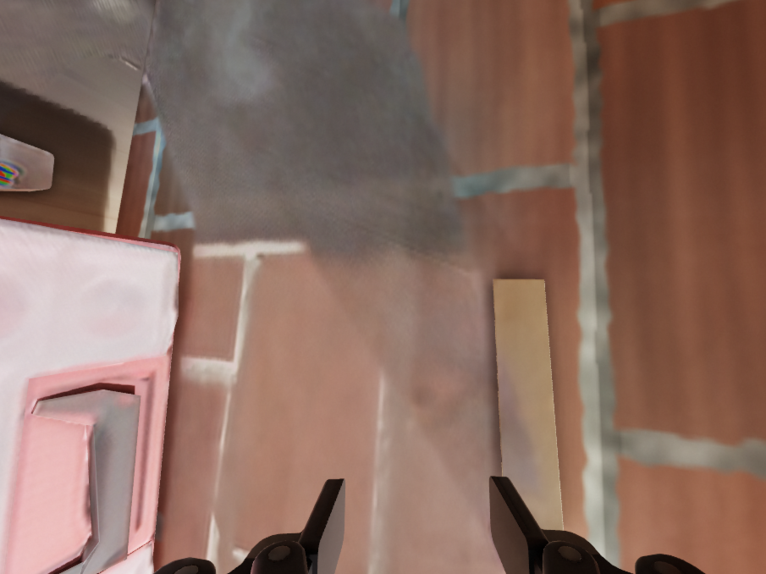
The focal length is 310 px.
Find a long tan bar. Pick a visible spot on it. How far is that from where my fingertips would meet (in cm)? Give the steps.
Where the fingertips would meet: pixel (416, 499), depth ≈ 12.0 cm
Long tan bar: pixel (525, 390), depth ≈ 19.9 cm
Forward = object depth - fingertip depth = 19.9 - 12.0 = 7.9 cm
Right of the fingertips ≈ 7.2 cm
Down from the fingertips ≈ -1.5 cm
Distance = √(forward² + right² + down²) = √(7.9² + 7.2² + (-1.5)²) = 10.8 cm
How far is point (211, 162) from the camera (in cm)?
35.1
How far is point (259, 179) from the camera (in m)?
0.325
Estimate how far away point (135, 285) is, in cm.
26.9
